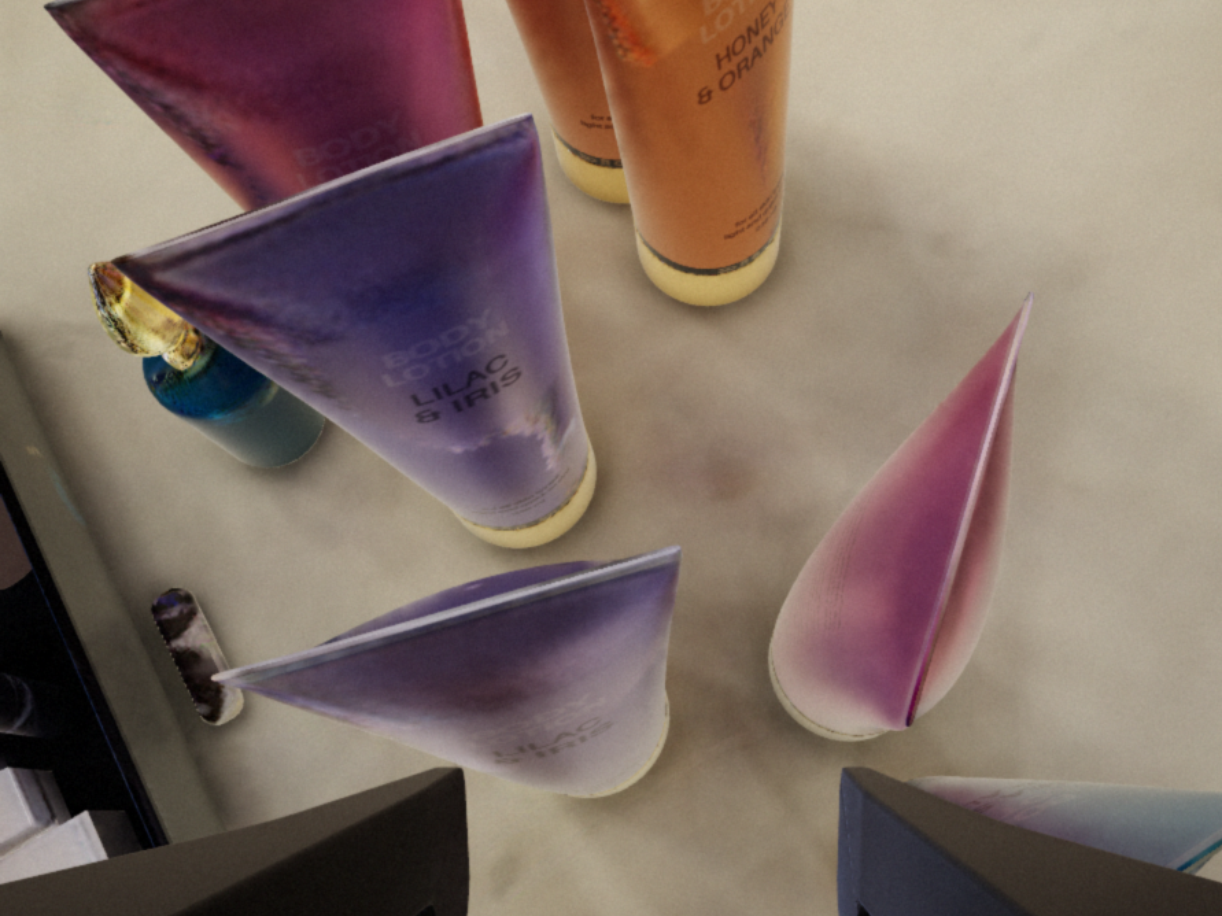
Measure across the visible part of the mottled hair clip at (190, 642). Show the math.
True span ≈ 4.5 cm
Endpoints: (166, 591), (228, 721)
Span in pixels = √((228 − 166)² + (721 − 591)²) = 144 px
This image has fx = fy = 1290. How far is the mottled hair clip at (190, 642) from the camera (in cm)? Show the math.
Depth = focal length × true span ÷ span in pixels = 1290 × 4.5 ÷ 144 = 40.3 cm
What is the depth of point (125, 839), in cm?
36.6
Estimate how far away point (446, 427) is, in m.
0.293
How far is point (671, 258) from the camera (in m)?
0.394
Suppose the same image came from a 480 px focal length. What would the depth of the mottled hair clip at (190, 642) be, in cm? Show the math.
Depth = focal length × true span ÷ span in pixels = 480 × 4.5 ÷ 144 = 15.0 cm
